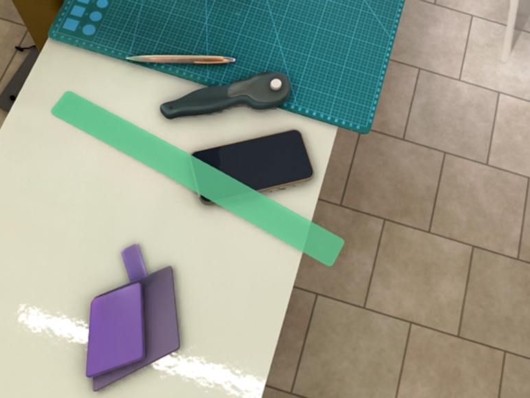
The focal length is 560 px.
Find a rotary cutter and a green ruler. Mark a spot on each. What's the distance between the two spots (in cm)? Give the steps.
Rotary cutter: pixel (253, 95), depth ≈ 72.4 cm
Green ruler: pixel (292, 223), depth ≈ 68.1 cm
Difference in the image plane ≈ 17.0 cm
Depth difference = 72.4 - 68.1 = 4.3 cm
Total distance = √(difference in the image plane² + depth difference²) = √(17.0² + 4.3²) = 17.5 cm
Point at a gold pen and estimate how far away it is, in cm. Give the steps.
Location: (179, 59)
Edge pixels: (130, 59), (235, 59)
Apparent size = 235 - 130 = 105 px
Actual size ≈ 13.8 cm
Distance = focal length × actual size / apparent size = 560 × 13.8 / 105 = 73.6 cm
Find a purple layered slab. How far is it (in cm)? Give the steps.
Location: (127, 318)
Edge pixels: (131, 373), (140, 250)
Apparent size = √((140 - 131)² + (373 - 250)²) = 123 px
Actual size ≈ 13.7 cm
Distance = focal length × actual size / apparent size = 560 × 13.7 / 123 = 62.4 cm
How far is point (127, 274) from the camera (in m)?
0.655
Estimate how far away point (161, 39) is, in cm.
76.2
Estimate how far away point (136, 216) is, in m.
0.680
